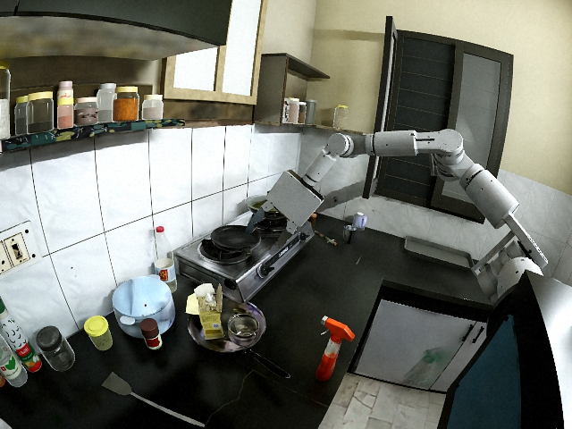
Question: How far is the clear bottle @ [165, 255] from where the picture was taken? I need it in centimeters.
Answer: 84.9

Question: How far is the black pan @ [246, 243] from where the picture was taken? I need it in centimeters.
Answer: 99.6

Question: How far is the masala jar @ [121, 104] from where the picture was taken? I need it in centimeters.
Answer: 51.9

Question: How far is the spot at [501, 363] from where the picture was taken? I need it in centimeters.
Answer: 20.8

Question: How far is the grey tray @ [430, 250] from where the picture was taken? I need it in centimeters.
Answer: 148.0

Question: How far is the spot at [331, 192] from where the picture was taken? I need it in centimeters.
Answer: 180.9

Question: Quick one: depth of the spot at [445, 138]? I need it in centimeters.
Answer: 60.7

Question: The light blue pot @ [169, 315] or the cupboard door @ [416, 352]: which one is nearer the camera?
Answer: light blue pot

